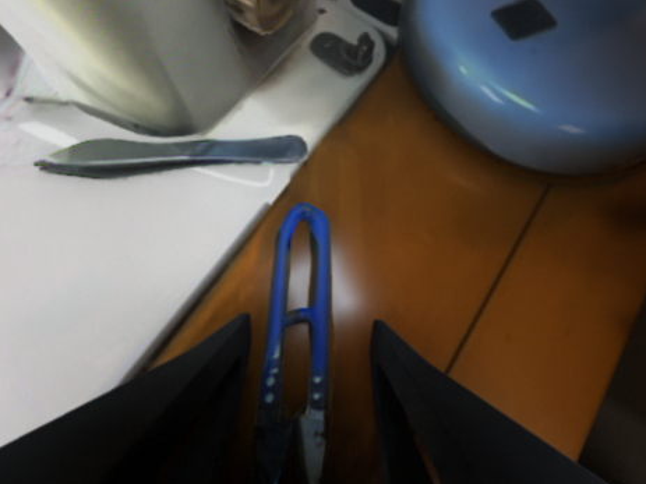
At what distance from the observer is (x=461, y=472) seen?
4.8cm

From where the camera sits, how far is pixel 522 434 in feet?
0.176

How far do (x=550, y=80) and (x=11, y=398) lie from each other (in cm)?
22.4

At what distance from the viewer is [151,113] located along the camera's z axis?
12.7cm

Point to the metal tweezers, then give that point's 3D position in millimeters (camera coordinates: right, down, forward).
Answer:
(276,151), at (-19, -36, 133)

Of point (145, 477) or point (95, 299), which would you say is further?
point (95, 299)

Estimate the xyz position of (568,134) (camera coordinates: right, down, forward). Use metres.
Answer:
(0.094, -0.041, 0.126)

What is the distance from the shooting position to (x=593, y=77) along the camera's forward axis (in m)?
0.125

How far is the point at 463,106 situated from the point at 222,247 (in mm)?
113

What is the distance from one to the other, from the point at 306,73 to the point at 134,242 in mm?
102

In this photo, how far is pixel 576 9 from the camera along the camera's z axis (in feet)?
0.426

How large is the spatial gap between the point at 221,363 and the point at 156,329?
0.159 feet

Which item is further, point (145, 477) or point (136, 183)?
point (136, 183)

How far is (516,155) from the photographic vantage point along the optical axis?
0.136 metres

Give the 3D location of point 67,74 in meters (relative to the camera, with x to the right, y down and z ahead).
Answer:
(-0.094, -0.062, 0.121)

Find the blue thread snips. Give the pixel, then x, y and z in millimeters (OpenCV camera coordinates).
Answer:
[311, 445], at (-4, 69, 110)

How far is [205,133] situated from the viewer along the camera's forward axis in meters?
0.138

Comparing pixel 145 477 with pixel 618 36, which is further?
pixel 618 36

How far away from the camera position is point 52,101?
139mm
